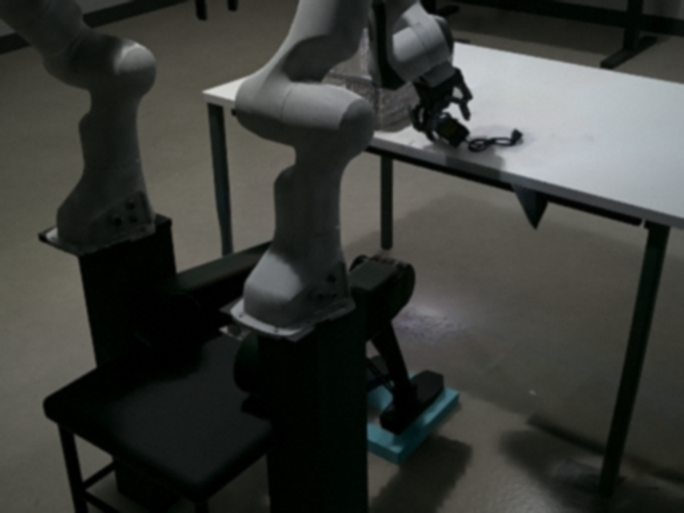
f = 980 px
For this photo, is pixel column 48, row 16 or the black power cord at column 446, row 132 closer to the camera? pixel column 48, row 16
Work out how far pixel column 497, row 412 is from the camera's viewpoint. 2.57 m
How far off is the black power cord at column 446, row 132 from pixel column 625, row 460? 0.92 m
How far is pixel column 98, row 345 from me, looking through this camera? 2.11 m
